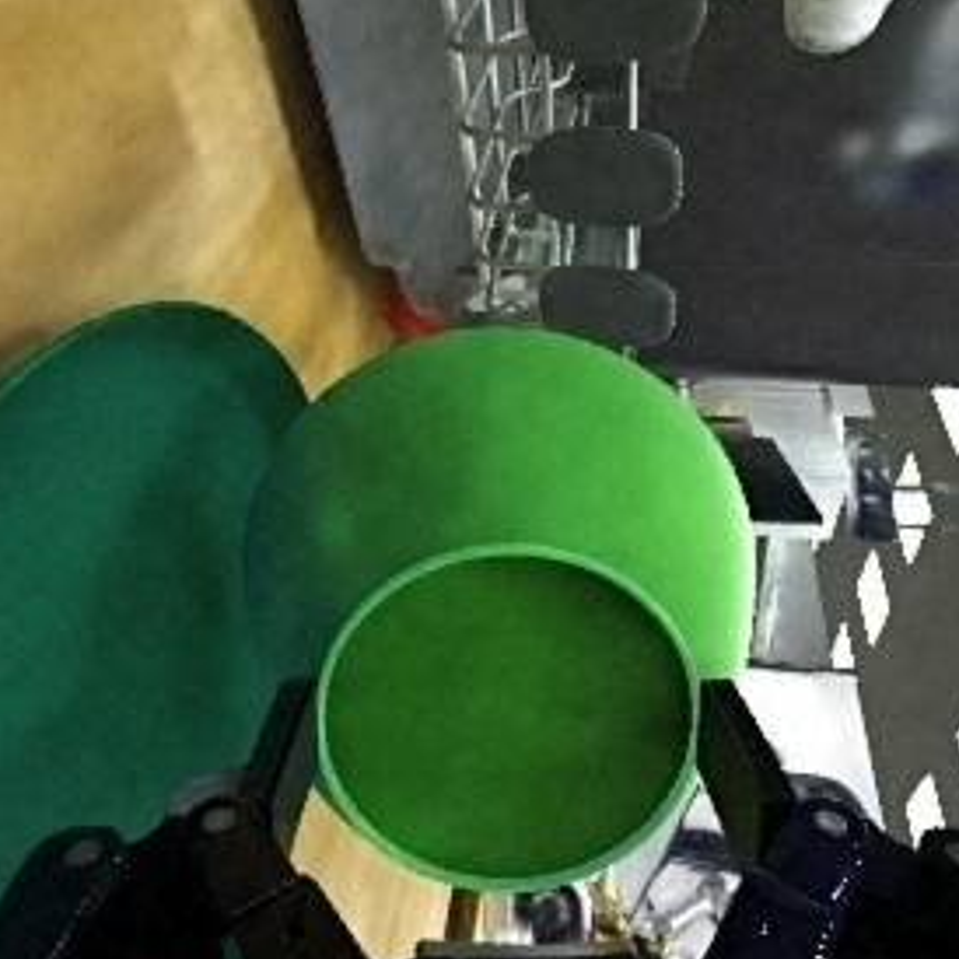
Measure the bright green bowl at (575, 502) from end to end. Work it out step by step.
Physical span ~ 13.7 cm
Opposite edges: (498, 326), (498, 892)
Apparent span = 892 - 326 = 566 px
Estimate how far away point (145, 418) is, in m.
0.190
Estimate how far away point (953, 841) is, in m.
0.111
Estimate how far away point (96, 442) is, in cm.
17.3
